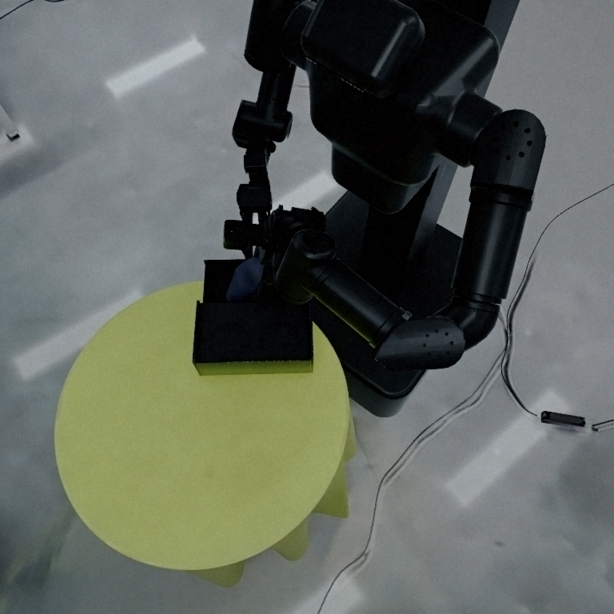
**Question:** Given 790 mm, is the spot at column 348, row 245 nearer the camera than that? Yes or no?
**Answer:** No.

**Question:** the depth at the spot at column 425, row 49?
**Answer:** 795 mm.

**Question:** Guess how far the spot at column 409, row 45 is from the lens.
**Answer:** 691 mm.

